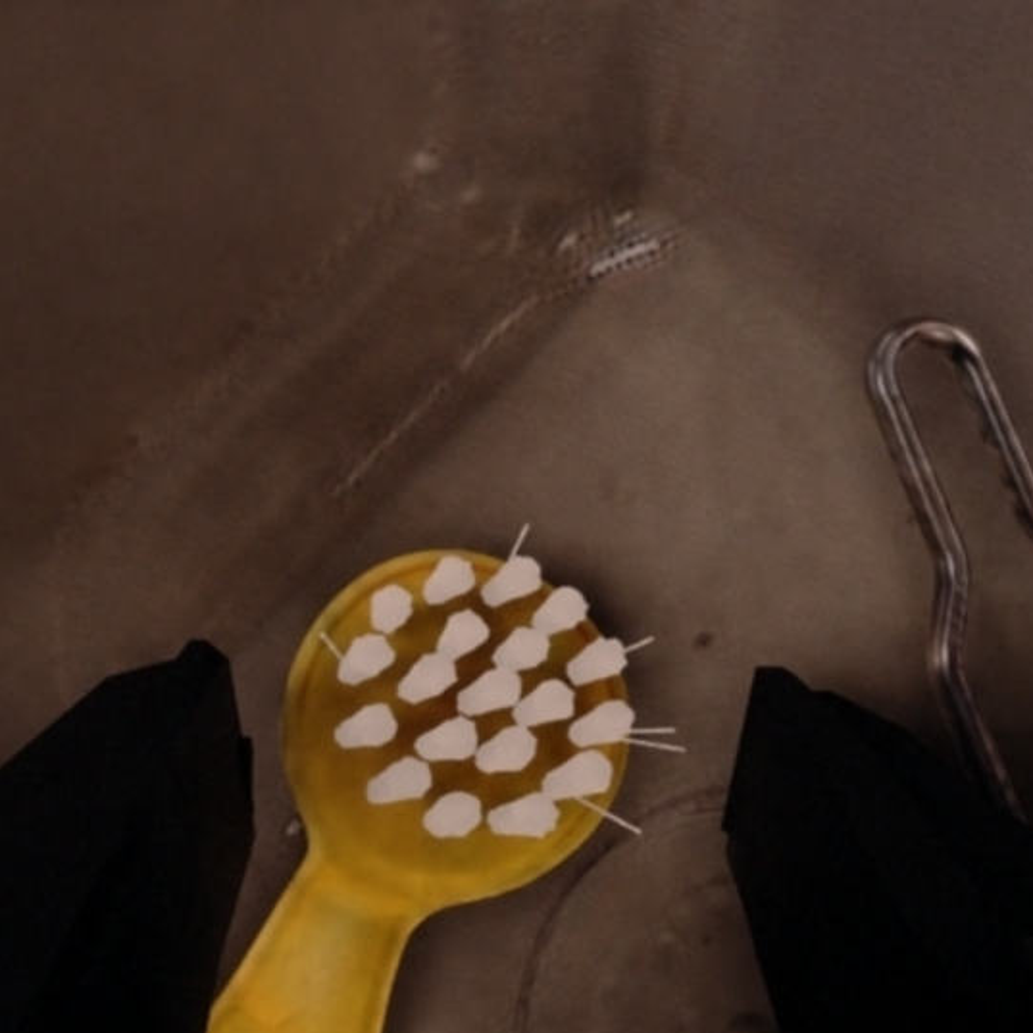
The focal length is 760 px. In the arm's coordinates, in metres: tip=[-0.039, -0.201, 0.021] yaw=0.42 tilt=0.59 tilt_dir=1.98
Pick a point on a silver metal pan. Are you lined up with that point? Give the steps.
Silver metal pan: pixel (1007, 447)
Where the gripper would land: (483, 730)
Offset right in the picture ≈ 0.050 m
Offset up in the picture ≈ 0.029 m
Picture right, in the arm's axes = (cos(yaw), sin(yaw)) = (cos(0.42), sin(0.42)) = (0.913, 0.408)
Picture up, in the arm's axes = (-sin(yaw), cos(yaw)) = (-0.408, 0.913)
Move = offset right · picture right + offset up · picture up = 0.050 · (0.913, 0.408) + 0.029 · (-0.408, 0.913) = (0.034, 0.047) m
Goal = tip + move = (-0.039, -0.201) + (0.034, 0.047) = (-0.005, -0.154) m
Length of the move = √(0.034² + 0.047²) = 0.058 m
Lined up (within 0.02 m)? 0.058 ≥ 0.02, so no
